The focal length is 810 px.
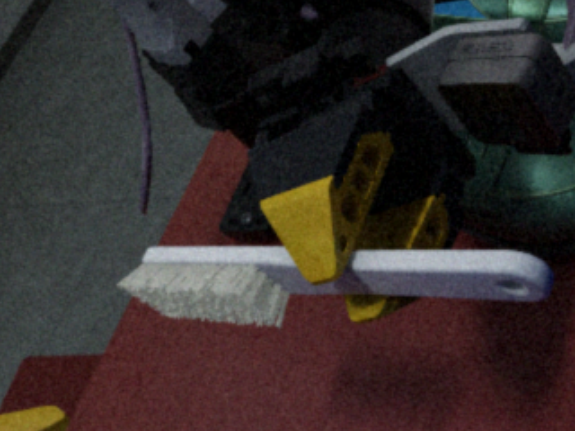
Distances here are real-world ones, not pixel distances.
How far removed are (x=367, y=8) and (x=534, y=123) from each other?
0.408 feet

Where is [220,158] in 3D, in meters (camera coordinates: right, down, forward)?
(-0.068, -0.057, 0.822)

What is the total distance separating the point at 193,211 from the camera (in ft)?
2.62

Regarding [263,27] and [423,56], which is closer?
[423,56]

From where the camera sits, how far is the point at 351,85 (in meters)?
0.35

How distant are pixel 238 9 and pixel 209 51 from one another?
0.512ft

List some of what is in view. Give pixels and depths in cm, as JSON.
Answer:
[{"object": "white shoe brush", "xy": [164, 270], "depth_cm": 39.5}]

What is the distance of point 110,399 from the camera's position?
0.71 metres

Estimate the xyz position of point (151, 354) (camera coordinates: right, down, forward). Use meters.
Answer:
(-0.119, 0.122, 0.710)

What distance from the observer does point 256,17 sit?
451 millimetres

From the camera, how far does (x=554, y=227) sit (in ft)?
1.58

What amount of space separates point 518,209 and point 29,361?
1.11 m

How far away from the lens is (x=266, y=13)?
0.45 meters

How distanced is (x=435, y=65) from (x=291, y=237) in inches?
3.93

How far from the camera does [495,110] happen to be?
1.040 feet

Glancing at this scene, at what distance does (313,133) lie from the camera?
0.33 meters
